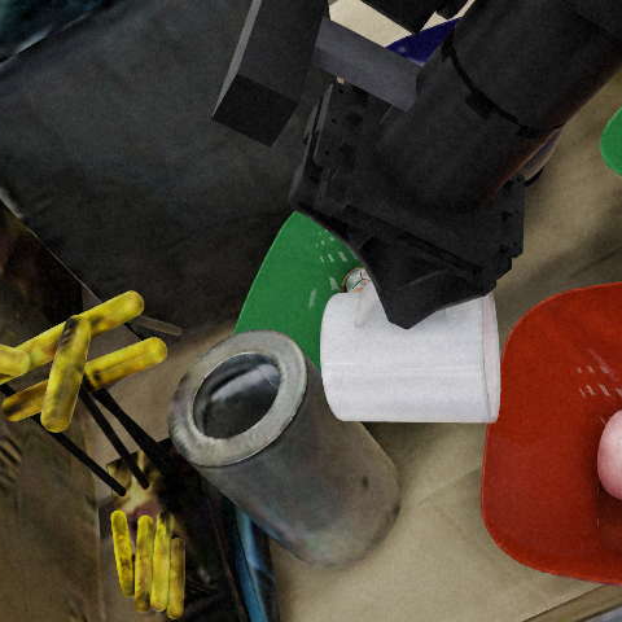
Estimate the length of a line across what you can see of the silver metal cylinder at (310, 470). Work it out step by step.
Real span ≈ 18.3 cm
Edge pixels: (198, 358), (382, 542)
Apparent span = √((382 - 198)² + (542 - 358)²) = 260 px
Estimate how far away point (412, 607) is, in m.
0.602
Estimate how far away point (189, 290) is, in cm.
83.9
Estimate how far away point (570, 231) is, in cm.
72.4
